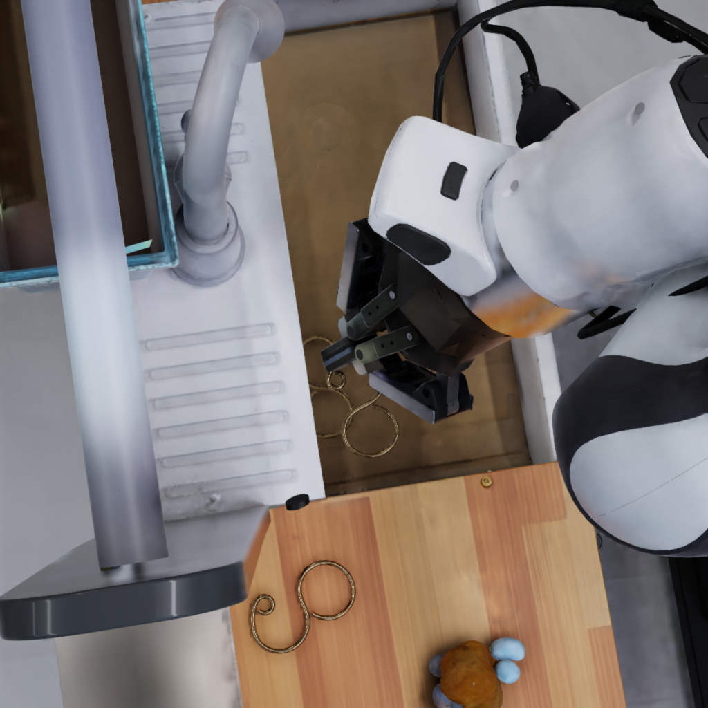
what's the real distance the faucet near 252,29 to the gold hook near 390,413
(in cm) Digits only.
=> 29.0
Is the gold hook near 390,413 less than 40cm from the camera?
=> no
distance from camera to the faucet near 252,29? (in cm) Digits only.
=> 67.4
Can you measure the spot at 242,634 to the spot at 543,48? (in cm) Digits only.
=> 87.2
